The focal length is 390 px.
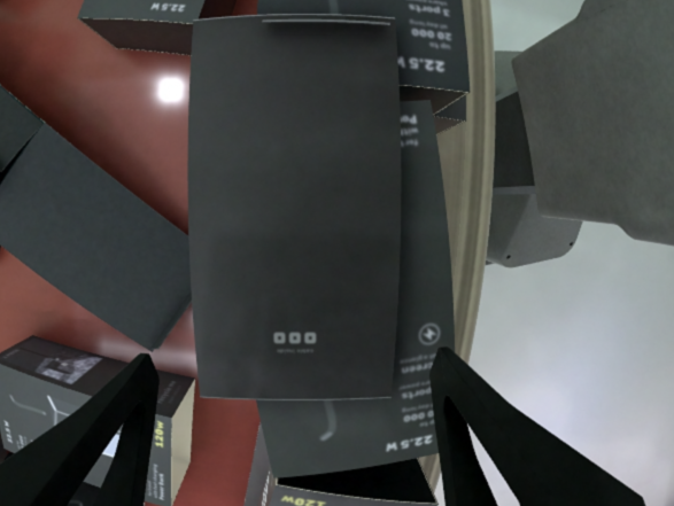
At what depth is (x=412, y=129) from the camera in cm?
16.4

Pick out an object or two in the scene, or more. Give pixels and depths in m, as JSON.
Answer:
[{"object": "flat black box", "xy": [258, 224], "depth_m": 0.151}]

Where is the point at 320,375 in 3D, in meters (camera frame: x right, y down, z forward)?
(-0.006, 0.053, 0.162)

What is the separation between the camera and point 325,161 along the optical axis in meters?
0.15

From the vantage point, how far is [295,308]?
0.16 meters

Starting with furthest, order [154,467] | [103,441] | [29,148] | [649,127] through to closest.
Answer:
[154,467] > [29,148] > [649,127] > [103,441]

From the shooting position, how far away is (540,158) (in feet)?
1.08

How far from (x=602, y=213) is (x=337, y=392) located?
248 mm

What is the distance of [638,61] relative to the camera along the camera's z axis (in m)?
0.18

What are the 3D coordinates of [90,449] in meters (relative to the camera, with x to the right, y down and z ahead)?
(-0.055, 0.045, 0.068)

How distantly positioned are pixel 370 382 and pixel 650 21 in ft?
0.89

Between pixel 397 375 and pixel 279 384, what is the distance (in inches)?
2.23

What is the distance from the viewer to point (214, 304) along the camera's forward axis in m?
0.15

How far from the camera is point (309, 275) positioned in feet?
0.51

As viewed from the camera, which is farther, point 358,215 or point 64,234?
point 64,234

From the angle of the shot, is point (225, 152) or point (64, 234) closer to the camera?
point (225, 152)

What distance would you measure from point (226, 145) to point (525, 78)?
0.31m

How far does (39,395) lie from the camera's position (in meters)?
0.23
